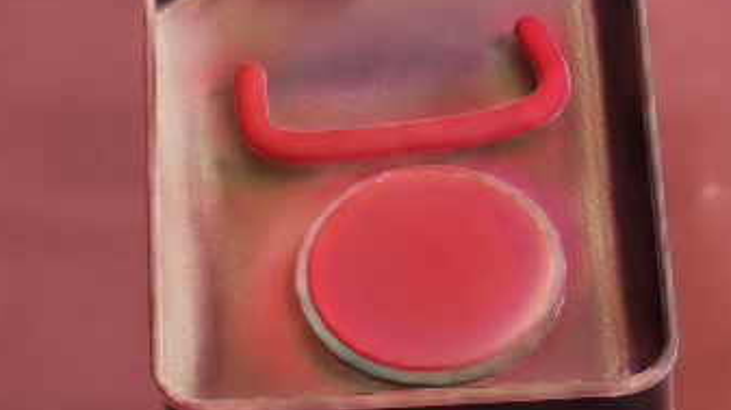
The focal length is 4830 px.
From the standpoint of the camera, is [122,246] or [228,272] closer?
[228,272]

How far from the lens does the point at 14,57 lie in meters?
1.27

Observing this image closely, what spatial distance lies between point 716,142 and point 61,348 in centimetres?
17.7

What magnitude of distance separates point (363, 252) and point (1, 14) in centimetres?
36.3

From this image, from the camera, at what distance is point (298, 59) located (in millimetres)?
964

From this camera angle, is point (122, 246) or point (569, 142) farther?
point (122, 246)

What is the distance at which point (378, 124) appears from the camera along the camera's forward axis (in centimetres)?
95.4

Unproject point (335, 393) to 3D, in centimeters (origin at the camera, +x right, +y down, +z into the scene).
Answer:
(-0.6, 3.6, 91.5)

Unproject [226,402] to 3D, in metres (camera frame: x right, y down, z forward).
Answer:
(-0.026, 0.037, 0.910)

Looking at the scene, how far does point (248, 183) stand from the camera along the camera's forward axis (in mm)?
946

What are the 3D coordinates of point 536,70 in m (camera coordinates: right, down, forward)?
(0.034, -0.027, 0.955)

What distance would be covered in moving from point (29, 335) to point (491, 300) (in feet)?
1.02

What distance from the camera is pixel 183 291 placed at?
3.055ft

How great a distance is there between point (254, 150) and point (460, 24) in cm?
5.2

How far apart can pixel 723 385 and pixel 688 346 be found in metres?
0.01

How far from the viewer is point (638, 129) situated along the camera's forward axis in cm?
95.1

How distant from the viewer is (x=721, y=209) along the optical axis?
4.028ft

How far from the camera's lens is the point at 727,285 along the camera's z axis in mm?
1213

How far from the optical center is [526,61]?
0.96 meters
